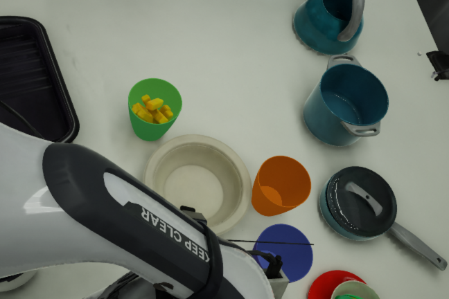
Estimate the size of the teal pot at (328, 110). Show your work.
Actual size ≈ 13.4 cm
Edges: (327, 143), (368, 70)
Size in the image = sqrt((368 - 327)^2 + (143 - 70)^2) = 84 px
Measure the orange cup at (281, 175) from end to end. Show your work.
Actual size ≈ 8.2 cm
Edges: (281, 155), (281, 213)
Size in the image = 213 - 155 = 58 px
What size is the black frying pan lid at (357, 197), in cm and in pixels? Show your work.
Actual size ≈ 11.2 cm
Edges: (334, 174), (389, 229)
Size in the image = sqrt((389 - 334)^2 + (229 - 174)^2) = 78 px
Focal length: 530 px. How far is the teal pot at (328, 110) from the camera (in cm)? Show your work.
Distance = focal length * actual size / size in the image = 530 * 13.4 / 84 = 84.5 cm
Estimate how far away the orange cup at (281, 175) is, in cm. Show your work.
Distance = focal length * actual size / size in the image = 530 * 8.2 / 58 = 74.9 cm
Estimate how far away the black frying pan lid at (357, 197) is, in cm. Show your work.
Distance = focal length * actual size / size in the image = 530 * 11.2 / 78 = 76.1 cm
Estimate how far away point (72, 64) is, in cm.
85.1
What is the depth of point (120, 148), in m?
0.80
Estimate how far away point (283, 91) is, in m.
0.90
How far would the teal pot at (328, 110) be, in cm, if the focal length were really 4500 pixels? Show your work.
Distance = focal length * actual size / size in the image = 4500 * 13.4 / 84 = 717.9 cm
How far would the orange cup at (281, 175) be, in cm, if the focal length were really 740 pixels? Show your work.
Distance = focal length * actual size / size in the image = 740 * 8.2 / 58 = 104.6 cm
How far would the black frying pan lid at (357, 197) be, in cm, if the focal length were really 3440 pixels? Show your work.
Distance = focal length * actual size / size in the image = 3440 * 11.2 / 78 = 493.9 cm
